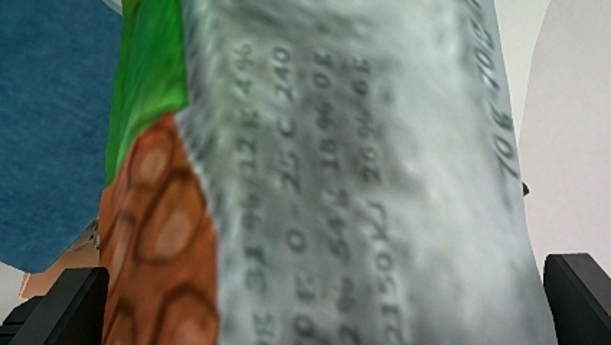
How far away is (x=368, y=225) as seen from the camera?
0.445 feet

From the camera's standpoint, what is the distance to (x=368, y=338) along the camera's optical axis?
128 millimetres

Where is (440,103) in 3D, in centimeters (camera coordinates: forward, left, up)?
(15.4, -2.6, 1.3)

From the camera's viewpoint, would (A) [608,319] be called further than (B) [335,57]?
No

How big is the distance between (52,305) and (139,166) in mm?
30

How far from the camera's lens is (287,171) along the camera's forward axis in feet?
0.449

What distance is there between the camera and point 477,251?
142mm

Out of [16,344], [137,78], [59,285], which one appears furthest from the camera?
[137,78]

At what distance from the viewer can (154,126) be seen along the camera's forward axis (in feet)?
0.489

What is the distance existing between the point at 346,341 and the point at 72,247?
1.294 metres

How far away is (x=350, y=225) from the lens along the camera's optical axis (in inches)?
5.32

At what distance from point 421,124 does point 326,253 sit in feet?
0.105

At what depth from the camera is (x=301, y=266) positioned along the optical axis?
0.131 meters

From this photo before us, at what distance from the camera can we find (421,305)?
0.432ft

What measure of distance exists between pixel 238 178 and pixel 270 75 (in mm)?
21

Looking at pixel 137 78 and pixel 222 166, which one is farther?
pixel 137 78

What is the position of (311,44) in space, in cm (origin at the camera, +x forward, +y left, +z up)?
(15.1, -0.1, 2.4)

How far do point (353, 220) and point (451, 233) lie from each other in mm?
18

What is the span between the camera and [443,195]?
0.143 meters

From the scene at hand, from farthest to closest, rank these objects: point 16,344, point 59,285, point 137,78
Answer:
point 137,78 → point 59,285 → point 16,344

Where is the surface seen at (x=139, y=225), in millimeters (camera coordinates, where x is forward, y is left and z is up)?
(142, 29, -9)

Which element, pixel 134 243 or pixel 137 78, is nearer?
pixel 134 243

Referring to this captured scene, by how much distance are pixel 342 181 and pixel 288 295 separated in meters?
0.022
